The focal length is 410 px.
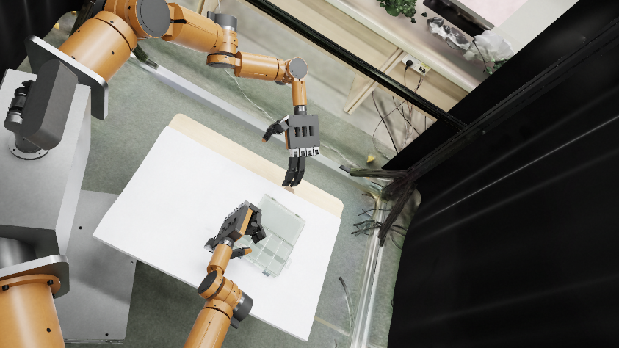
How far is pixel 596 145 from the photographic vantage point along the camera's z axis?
5.203 feet

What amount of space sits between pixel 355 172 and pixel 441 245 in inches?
27.55

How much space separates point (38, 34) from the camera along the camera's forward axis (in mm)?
2011

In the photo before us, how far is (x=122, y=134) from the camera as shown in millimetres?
2141

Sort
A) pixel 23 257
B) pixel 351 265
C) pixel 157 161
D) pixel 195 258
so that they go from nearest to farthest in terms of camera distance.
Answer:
pixel 23 257 → pixel 195 258 → pixel 157 161 → pixel 351 265

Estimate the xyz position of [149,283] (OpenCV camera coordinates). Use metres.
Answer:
(-0.745, 0.506, 1.876)

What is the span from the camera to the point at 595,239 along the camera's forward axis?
1380 mm

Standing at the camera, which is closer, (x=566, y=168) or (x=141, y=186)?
(x=141, y=186)

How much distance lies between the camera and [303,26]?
1941 millimetres

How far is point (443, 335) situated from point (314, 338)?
64.5cm

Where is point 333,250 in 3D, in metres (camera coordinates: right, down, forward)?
(0.138, 0.445, 2.393)

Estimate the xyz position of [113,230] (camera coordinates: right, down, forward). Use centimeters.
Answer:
(-63.3, 18.3, 129.7)

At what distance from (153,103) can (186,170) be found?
3.255 feet

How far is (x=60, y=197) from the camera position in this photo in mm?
760

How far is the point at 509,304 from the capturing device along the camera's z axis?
156.7cm

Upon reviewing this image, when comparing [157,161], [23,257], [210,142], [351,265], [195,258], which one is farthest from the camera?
[351,265]

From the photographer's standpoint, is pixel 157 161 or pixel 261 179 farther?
pixel 261 179

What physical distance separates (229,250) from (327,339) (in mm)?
1192

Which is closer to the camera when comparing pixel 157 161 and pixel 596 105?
pixel 157 161

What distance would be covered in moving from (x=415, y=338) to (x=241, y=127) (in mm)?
1500

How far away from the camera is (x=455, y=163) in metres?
2.474

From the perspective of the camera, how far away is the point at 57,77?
67.1 centimetres

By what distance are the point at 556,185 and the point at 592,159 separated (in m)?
0.147
